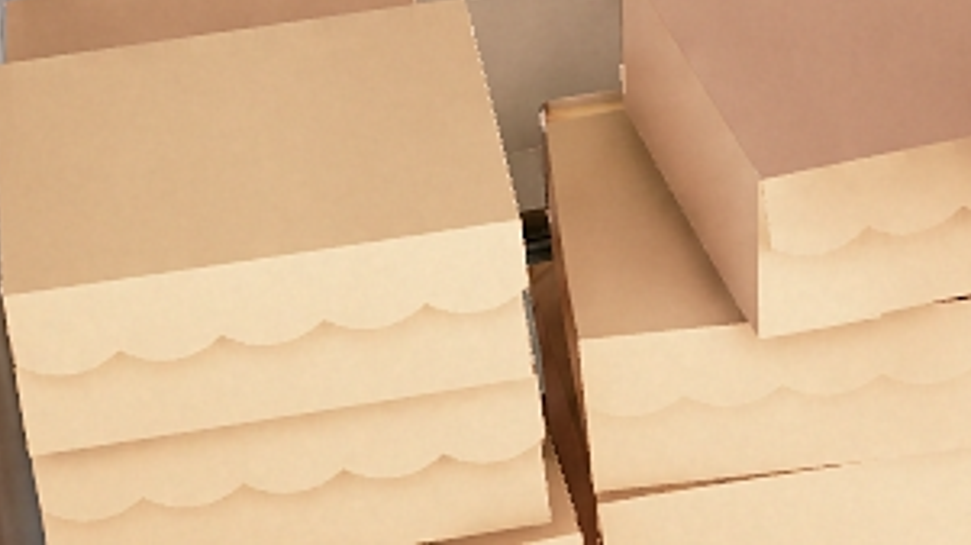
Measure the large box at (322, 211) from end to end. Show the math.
True span ≈ 20.1 cm
Edges: (0, 262), (508, 183)
Span in pixels = √((508 - 0)² + (262 - 183)²) = 514 px
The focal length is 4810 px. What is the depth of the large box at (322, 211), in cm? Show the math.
Distance = focal length × true span / span in pixels = 4810 × 20.1 / 514 = 188.1 cm
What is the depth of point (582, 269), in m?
1.98
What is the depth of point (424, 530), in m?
1.94
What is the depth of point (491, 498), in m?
1.94
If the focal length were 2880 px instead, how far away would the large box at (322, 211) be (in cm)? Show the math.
Distance = focal length × true span / span in pixels = 2880 × 20.1 / 514 = 112.6 cm
